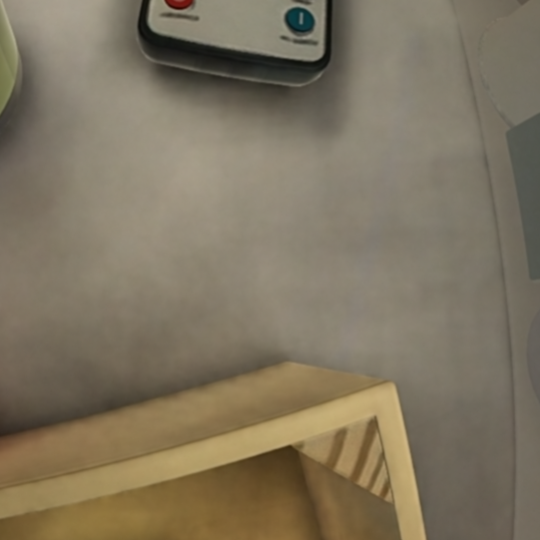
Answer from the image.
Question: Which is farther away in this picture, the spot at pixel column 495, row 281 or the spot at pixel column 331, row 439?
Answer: The spot at pixel column 495, row 281.

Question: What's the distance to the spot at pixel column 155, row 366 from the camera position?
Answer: 0.136 meters.

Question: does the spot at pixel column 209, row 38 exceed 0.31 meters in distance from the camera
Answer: No.

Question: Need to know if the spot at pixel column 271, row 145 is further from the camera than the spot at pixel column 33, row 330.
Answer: Yes.

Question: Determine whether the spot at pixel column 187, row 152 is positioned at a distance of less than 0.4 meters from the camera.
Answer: Yes.

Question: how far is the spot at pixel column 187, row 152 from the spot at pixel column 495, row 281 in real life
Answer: 0.099 meters.

